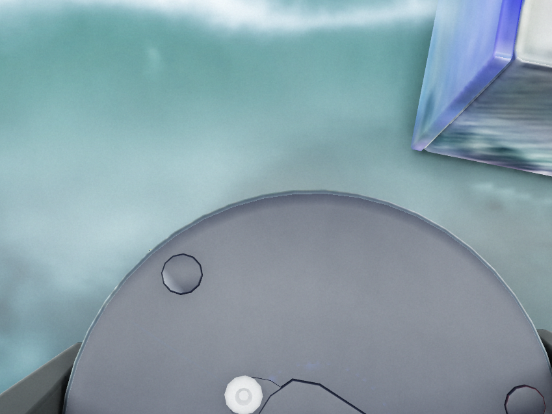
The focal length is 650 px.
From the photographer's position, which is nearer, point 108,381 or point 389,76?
point 108,381

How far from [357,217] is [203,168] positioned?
11.8 cm

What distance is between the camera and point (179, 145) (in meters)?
0.188

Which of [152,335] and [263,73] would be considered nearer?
[152,335]

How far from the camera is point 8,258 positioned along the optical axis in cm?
18.6

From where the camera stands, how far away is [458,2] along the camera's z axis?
150 mm

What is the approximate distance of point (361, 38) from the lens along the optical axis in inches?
7.46

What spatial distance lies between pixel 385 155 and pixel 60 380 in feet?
0.426

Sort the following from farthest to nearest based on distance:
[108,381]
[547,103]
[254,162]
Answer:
1. [254,162]
2. [547,103]
3. [108,381]

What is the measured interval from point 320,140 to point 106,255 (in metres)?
0.069

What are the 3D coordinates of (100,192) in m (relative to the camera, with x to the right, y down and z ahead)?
(-0.050, -0.004, 0.187)

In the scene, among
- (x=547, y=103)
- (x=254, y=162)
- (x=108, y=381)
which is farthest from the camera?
(x=254, y=162)

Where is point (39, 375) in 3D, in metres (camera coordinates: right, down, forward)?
(-0.027, 0.019, 0.074)

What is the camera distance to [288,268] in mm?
73

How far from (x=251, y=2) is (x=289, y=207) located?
0.132m

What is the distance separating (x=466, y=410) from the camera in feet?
0.233

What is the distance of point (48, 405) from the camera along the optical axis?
6.9 centimetres

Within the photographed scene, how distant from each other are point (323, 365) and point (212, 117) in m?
0.127

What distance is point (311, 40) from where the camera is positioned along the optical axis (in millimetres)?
190

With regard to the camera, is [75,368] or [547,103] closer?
[75,368]

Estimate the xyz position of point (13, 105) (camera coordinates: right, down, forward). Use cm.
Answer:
(-7.6, -2.9, 19.0)

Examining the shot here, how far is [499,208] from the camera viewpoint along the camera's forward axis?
0.600 feet
